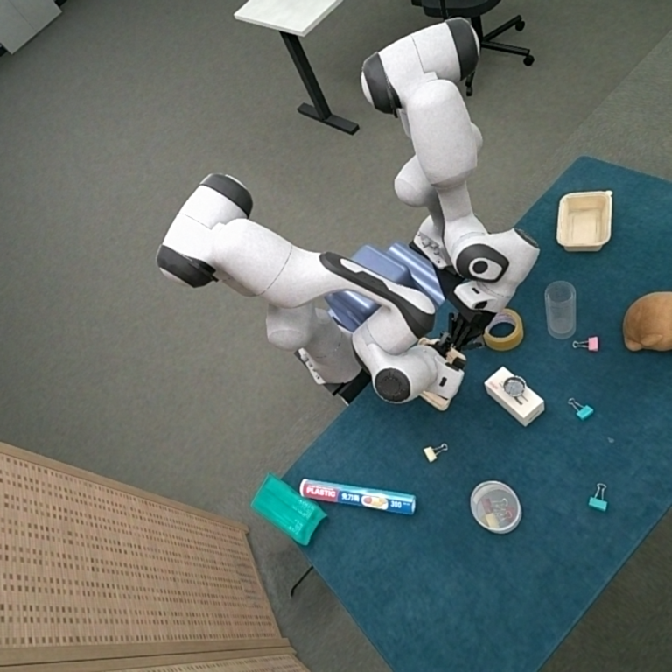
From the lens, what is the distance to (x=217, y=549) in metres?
1.796

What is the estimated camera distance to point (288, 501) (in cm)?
126.1

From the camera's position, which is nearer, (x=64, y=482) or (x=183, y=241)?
(x=183, y=241)

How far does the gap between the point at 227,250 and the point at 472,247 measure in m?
0.514

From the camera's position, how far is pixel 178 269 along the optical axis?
859 millimetres

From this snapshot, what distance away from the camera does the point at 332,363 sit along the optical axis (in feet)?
4.416

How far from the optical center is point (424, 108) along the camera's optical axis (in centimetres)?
86.0

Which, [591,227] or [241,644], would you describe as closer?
[591,227]

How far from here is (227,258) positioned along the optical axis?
0.823 m

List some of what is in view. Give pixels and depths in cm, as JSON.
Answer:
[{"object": "clear cylindrical container", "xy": [564, 296], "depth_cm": 118.3}, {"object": "blue cylinder", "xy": [402, 505], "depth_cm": 116.0}, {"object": "beige tray", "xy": [583, 215], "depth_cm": 140.1}, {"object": "white box", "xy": [528, 402], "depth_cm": 114.9}]

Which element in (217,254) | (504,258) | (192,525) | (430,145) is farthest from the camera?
(192,525)

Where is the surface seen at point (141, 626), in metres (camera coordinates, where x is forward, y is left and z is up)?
(1.233, 0.485, -0.724)

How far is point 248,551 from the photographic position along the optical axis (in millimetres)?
2007

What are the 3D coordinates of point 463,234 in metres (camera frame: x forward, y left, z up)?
(1.076, -0.277, 0.222)

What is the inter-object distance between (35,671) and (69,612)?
0.527 ft

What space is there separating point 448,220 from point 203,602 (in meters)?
1.332

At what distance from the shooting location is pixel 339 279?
86.4cm

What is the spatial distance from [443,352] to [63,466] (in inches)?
41.11
